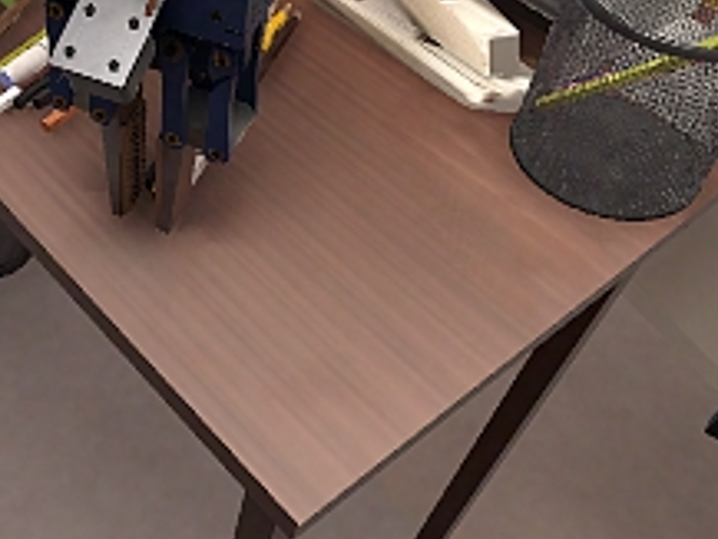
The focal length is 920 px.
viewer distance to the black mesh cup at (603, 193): 44.8 cm.
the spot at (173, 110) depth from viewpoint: 33.7 cm.
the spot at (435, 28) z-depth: 49.6 cm.
